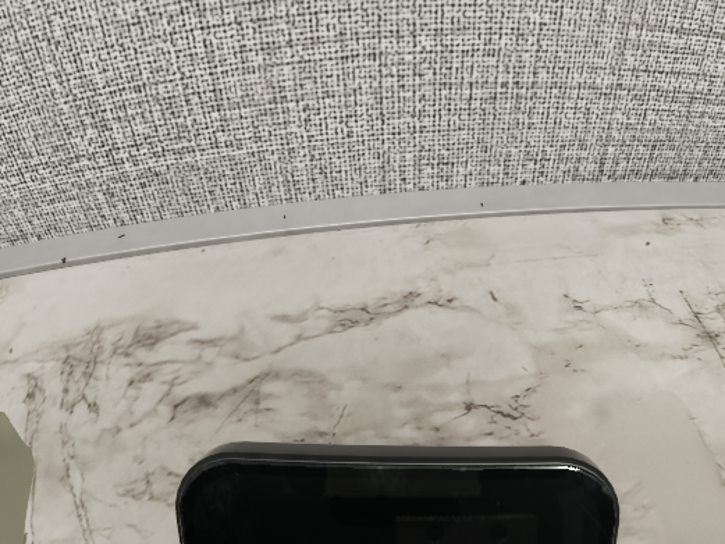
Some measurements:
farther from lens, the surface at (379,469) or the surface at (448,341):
the surface at (448,341)
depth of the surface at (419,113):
0.374m
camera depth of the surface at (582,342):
0.298m
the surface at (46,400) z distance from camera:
0.296m
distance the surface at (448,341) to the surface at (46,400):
0.221m
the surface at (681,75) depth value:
0.355m
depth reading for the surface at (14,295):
0.353m
